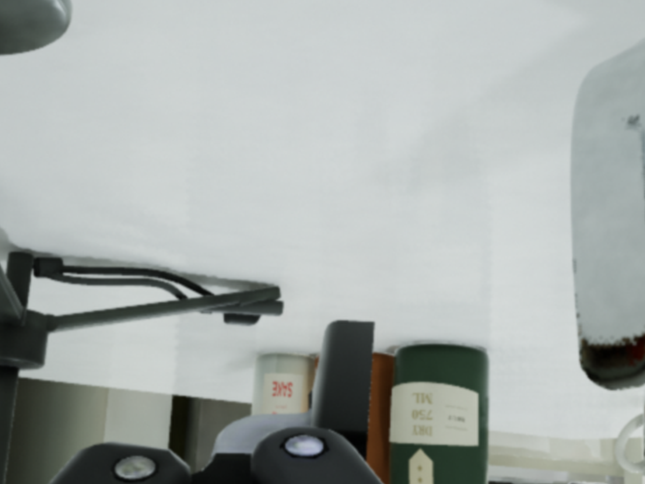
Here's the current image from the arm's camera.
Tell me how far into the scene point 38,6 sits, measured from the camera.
6 inches
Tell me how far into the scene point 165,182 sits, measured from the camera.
20 inches
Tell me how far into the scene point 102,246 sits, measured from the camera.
26 inches
